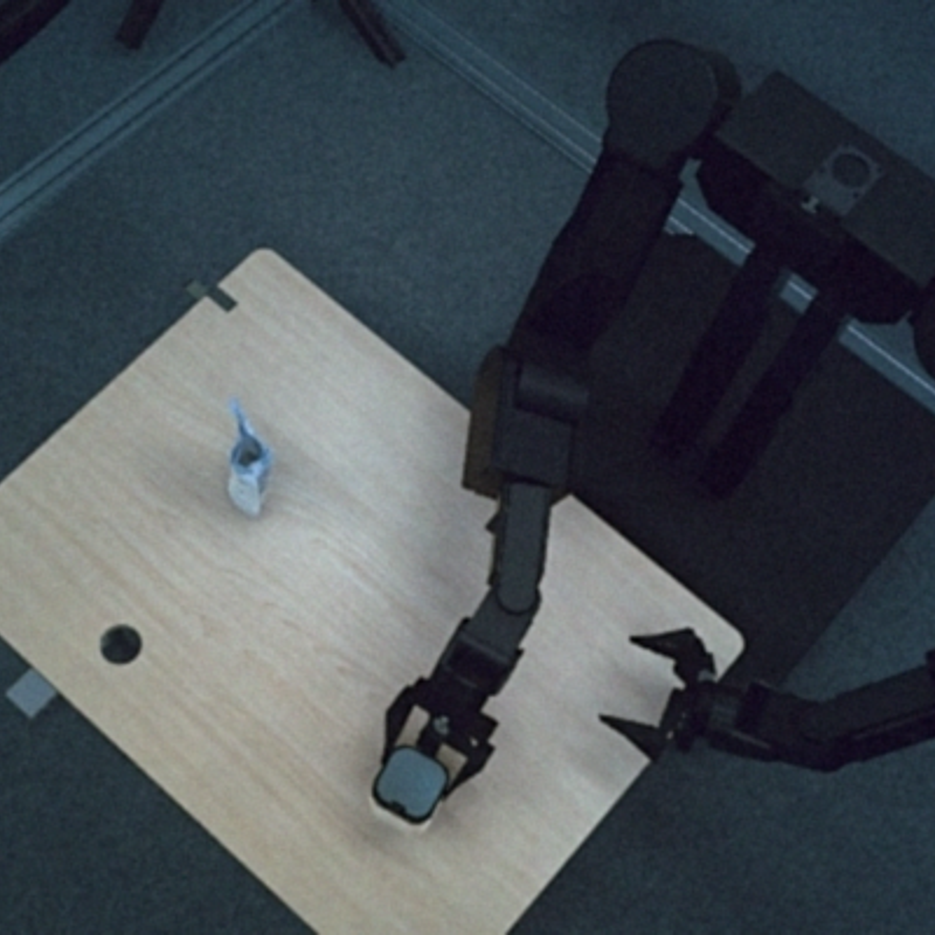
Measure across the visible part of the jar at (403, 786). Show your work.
Physical size: about 7.4 cm
Edges: (377, 773), (439, 804)
Size in pixels = sqrt((439 - 377)^2 + (804 - 773)^2) = 69 px
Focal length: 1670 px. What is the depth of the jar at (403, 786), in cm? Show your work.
Depth = focal length * physical size / size in pixels = 1670 * 7.4 / 69 = 179.1 cm
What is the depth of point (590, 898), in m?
2.497
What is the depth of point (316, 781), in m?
1.914
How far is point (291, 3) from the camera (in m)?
3.101
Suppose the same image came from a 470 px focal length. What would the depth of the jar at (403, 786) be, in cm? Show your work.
Depth = focal length * physical size / size in pixels = 470 * 7.4 / 69 = 50.4 cm
